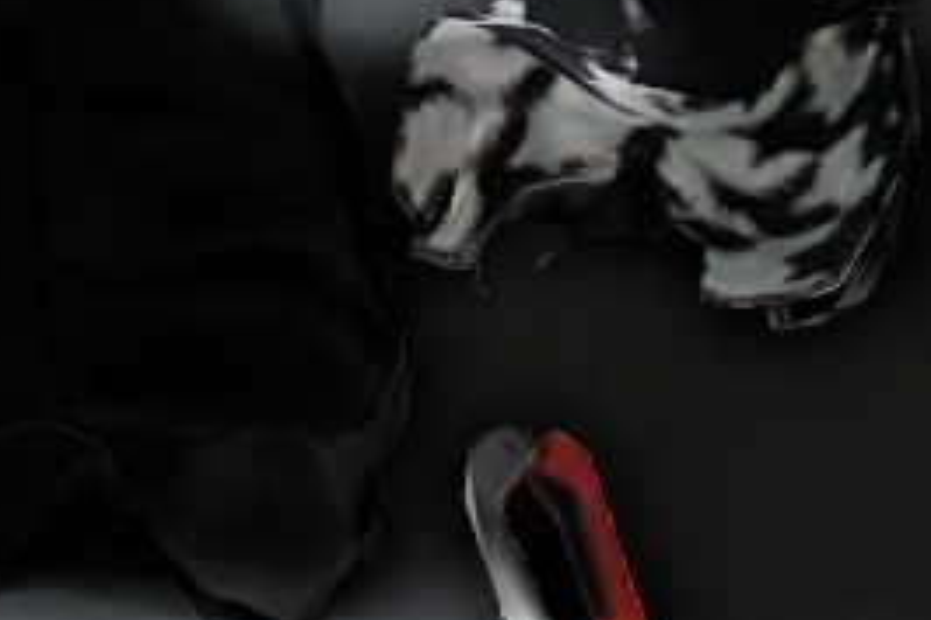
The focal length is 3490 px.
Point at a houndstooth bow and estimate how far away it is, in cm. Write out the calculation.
Pixel: (533, 155)
Edges: (395, 143), (919, 172)
Apparent size = √((919 − 395)² + (172 − 143)²) = 525 px
Actual size ≈ 8.5 cm
Distance = focal length × actual size / apparent size = 3490 × 8.5 / 525 = 56.5 cm
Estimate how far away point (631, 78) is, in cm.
57.5
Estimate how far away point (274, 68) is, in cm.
57.7
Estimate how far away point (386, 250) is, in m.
0.562
